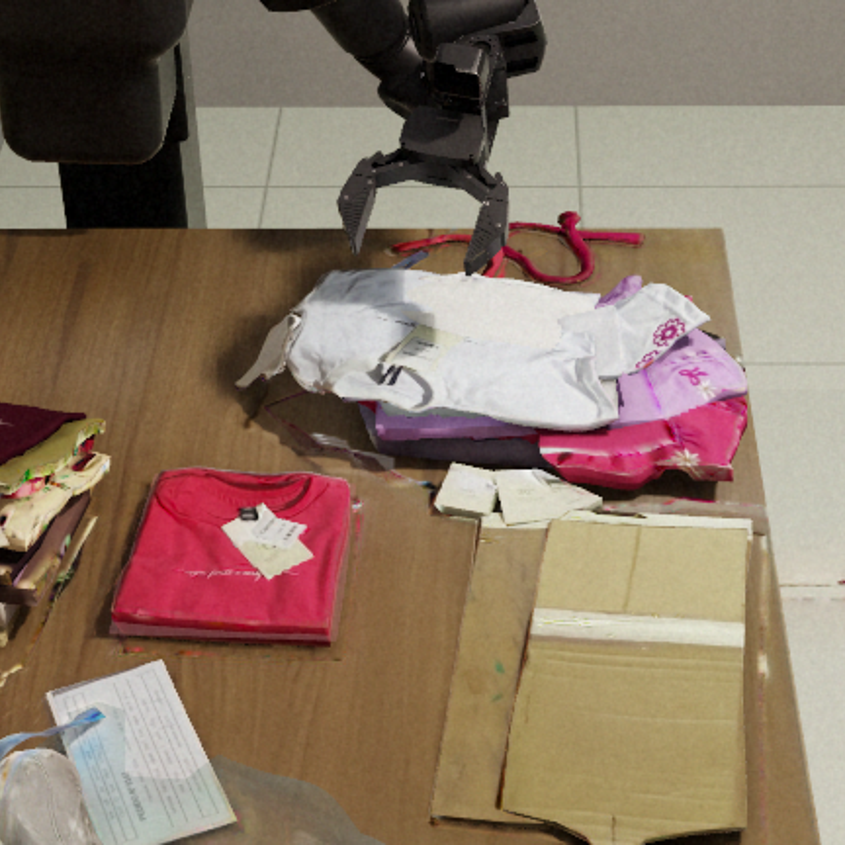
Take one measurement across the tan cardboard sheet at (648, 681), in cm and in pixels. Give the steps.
Physical size ~ 19.0 cm
Edge pixels: (520, 681), (743, 682)
Apparent size = sqrt((743 - 520)**2 + (682 - 681)**2) = 223 px
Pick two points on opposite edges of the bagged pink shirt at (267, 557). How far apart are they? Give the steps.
Physical size ~ 19.8 cm
Edge pixels: (133, 547), (347, 563)
Apparent size = sqrt((347 - 133)**2 + (563 - 547)**2) = 215 px
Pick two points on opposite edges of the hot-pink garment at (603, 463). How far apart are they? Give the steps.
Physical size ~ 23.6 cm
Edge pixels: (497, 482), (739, 441)
Apparent size = sqrt((739 - 497)**2 + (482 - 441)**2) = 245 px
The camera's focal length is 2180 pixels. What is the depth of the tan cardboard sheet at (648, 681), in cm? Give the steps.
Depth = focal length * physical size / apparent size = 2180 * 19.0 / 223 = 185.7 cm
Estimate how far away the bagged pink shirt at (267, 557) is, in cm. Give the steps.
Depth = focal length * physical size / apparent size = 2180 * 19.8 / 215 = 200.8 cm
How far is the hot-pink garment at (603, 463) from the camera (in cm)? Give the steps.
Depth = focal length * physical size / apparent size = 2180 * 23.6 / 245 = 210.0 cm
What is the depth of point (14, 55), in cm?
230.8
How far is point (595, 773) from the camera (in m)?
1.782
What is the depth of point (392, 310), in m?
2.235
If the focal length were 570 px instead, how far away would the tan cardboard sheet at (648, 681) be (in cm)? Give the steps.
Depth = focal length * physical size / apparent size = 570 * 19.0 / 223 = 48.6 cm
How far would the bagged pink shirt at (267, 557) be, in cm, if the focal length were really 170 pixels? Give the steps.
Depth = focal length * physical size / apparent size = 170 * 19.8 / 215 = 15.7 cm
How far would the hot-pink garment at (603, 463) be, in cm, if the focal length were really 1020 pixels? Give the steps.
Depth = focal length * physical size / apparent size = 1020 * 23.6 / 245 = 98.3 cm
